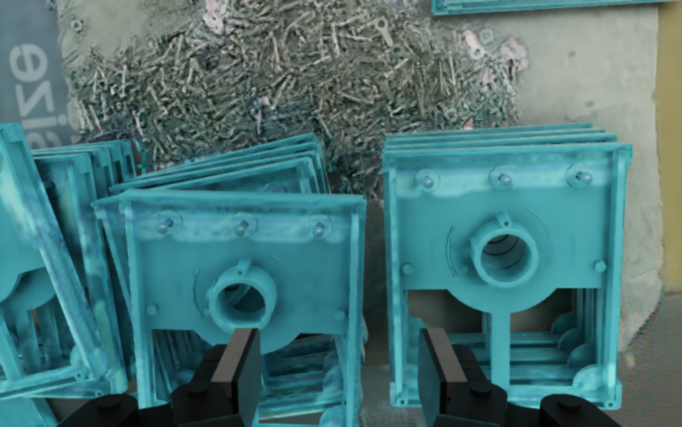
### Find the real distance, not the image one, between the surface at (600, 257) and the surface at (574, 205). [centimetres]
2.5 cm

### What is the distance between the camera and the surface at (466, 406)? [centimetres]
13.7 cm

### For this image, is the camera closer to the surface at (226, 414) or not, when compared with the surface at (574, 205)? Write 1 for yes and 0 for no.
1

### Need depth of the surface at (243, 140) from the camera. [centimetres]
32.5 cm

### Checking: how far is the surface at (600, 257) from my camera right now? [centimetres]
26.1 cm

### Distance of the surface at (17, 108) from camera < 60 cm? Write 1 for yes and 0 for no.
1

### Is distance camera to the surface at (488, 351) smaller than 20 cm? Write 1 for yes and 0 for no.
0

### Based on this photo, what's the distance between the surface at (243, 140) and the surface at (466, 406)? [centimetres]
21.9 cm

